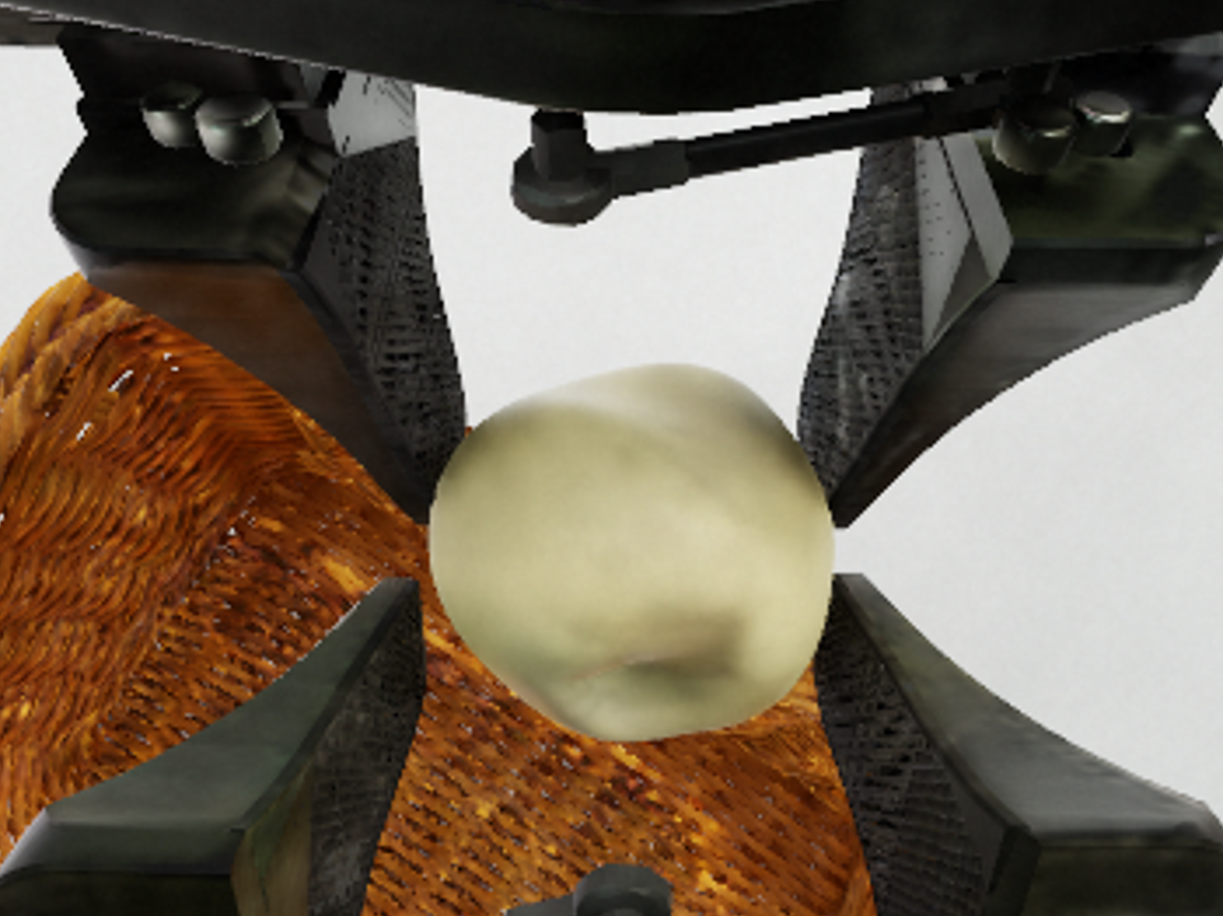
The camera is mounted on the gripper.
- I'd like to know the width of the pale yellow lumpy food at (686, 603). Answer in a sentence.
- The pale yellow lumpy food at (686, 603) is approximately 5.4 cm in width.
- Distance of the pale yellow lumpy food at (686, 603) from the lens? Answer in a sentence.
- In this image, the depth of the pale yellow lumpy food at (686, 603) is roughly 11.1 cm.
